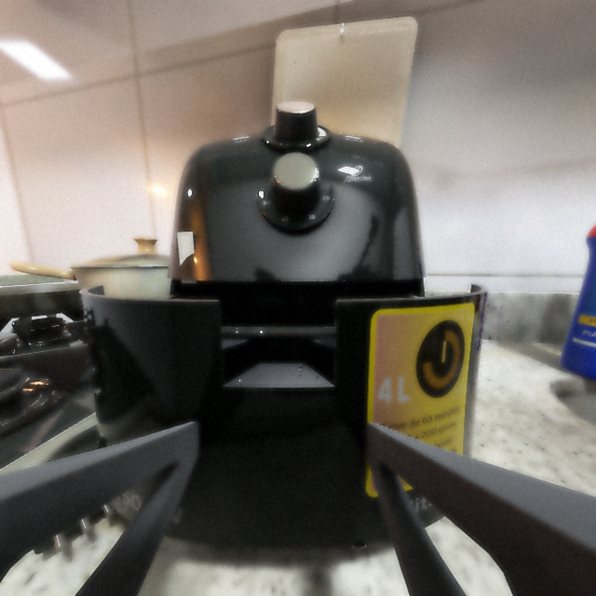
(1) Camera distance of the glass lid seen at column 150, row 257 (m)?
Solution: ~0.368 metres
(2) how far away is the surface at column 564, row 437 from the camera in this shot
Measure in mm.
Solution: ~193 millimetres
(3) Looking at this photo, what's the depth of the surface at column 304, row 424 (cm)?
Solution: ~8.9 centimetres
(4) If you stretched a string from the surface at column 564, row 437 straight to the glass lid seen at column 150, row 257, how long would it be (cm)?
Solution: ~55.2 centimetres
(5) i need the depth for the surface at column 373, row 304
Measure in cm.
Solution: ~8.5 centimetres
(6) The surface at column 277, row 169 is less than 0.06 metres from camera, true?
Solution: no
